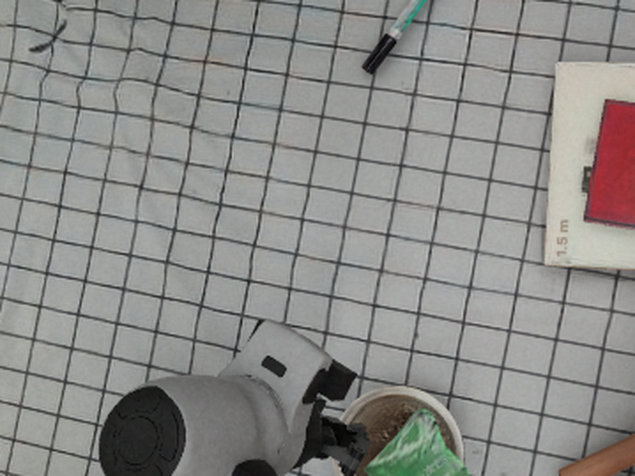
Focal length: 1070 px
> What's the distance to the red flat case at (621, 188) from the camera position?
101.8 centimeters
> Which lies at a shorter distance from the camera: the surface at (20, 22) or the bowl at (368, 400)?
the bowl at (368, 400)
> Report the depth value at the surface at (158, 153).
119.5 centimeters
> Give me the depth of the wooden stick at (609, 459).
102.9 centimeters
